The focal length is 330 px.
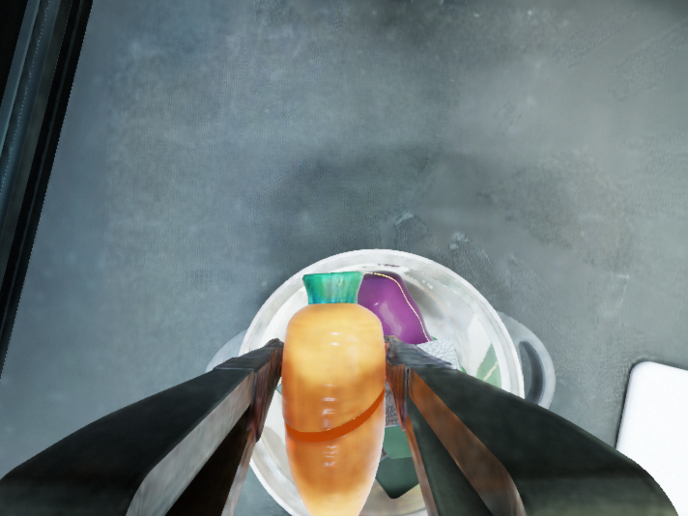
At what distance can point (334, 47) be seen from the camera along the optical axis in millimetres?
207

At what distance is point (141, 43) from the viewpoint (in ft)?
0.691

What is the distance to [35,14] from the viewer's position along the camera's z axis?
0.636 feet

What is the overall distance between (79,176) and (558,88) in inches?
11.58

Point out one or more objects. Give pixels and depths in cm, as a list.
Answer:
- orange carrot (327, 377): 9.3 cm

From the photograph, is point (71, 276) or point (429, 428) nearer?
point (429, 428)

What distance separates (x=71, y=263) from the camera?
0.199 m

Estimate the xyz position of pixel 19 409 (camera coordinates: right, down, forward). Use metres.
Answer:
(-0.192, 0.090, 0.192)

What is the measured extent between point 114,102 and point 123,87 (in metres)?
0.011

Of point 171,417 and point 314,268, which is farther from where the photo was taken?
point 314,268

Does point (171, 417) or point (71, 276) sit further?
point (71, 276)

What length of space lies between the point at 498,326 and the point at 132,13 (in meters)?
0.279

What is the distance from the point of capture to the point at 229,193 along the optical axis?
20.1 centimetres

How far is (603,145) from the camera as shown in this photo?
0.198 meters

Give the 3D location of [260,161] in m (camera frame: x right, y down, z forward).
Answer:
(-0.051, -0.058, 0.202)

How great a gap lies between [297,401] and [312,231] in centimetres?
11.7

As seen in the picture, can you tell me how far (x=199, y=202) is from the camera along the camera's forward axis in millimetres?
201

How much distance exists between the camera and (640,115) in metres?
0.199
